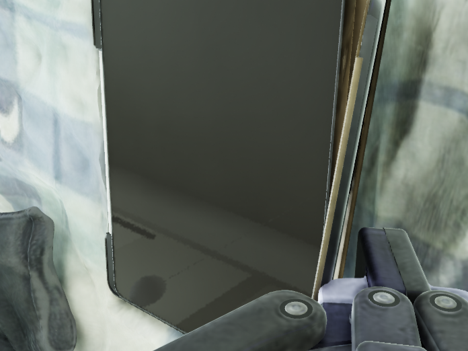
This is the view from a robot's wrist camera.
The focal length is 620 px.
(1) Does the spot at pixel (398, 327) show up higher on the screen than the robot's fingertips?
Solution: nope
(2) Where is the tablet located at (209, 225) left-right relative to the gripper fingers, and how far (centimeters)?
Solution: left: 8 cm
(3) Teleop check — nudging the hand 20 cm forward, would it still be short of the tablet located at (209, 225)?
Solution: yep
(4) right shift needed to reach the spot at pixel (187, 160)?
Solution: nope
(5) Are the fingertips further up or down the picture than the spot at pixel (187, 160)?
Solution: down
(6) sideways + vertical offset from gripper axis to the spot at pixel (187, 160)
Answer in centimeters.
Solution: left: 10 cm; down: 6 cm
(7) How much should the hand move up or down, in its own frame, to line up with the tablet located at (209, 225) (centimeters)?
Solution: down: 11 cm
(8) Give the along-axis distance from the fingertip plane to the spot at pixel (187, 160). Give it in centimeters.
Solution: 27 cm
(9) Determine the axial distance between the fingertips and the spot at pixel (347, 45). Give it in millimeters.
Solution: 204 mm
